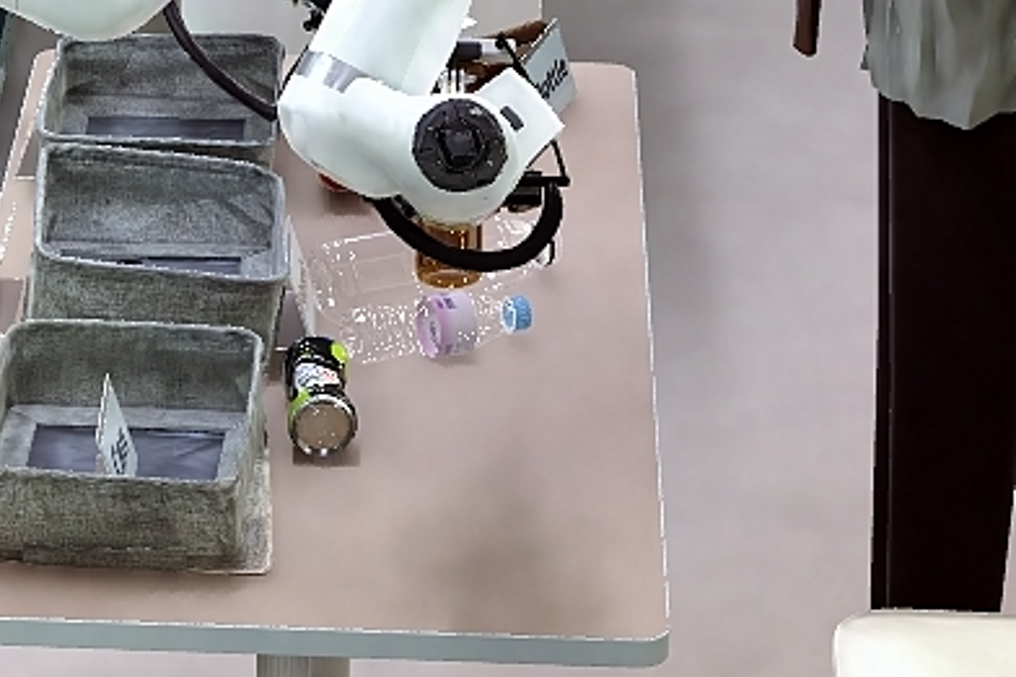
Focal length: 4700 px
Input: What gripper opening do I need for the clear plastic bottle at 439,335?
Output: Approximately 0.05 m.
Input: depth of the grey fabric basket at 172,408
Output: Approximately 3.96 m.
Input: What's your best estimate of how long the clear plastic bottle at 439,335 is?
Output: Approximately 0.16 m.
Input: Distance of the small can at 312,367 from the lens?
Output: Approximately 3.95 m.
